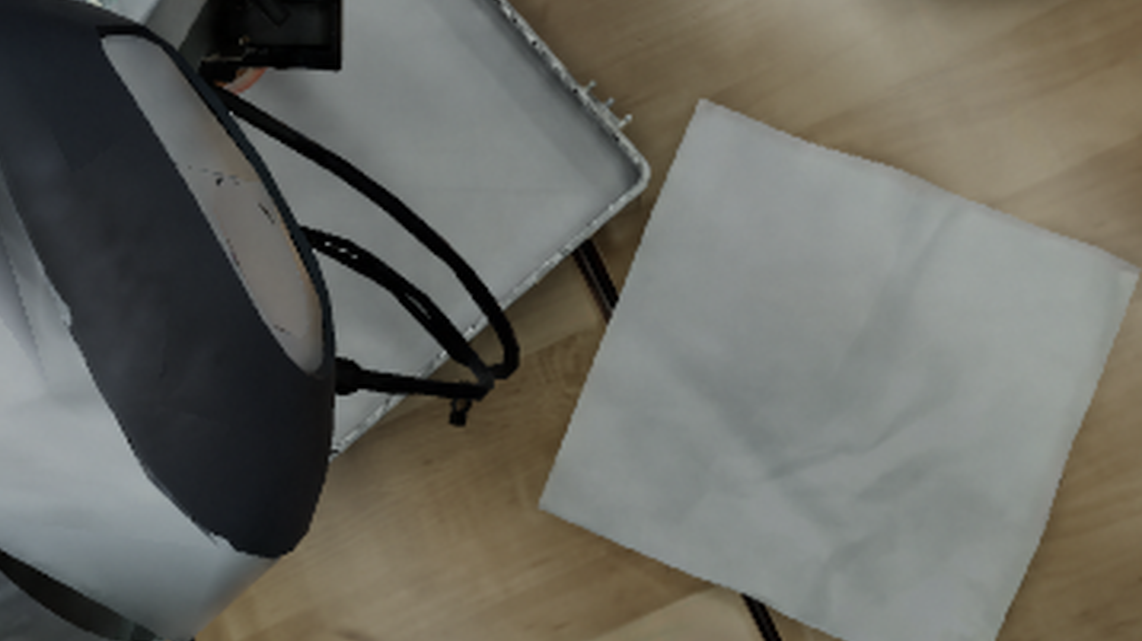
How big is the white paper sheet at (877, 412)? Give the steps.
Actual size: about 16.5 cm
Opposite edges: (615, 309), (1058, 483)
Size in the image = sqrt((1058 - 615)^2 + (483 - 309)^2) = 476 px
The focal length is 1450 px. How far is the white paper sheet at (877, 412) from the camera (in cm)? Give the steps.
Distance = focal length * actual size / size in the image = 1450 * 16.5 / 476 = 50.3 cm
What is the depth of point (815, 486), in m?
0.53
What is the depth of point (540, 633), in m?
0.54
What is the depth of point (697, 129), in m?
0.54
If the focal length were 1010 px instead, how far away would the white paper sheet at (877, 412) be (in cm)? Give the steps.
Distance = focal length * actual size / size in the image = 1010 * 16.5 / 476 = 35.0 cm
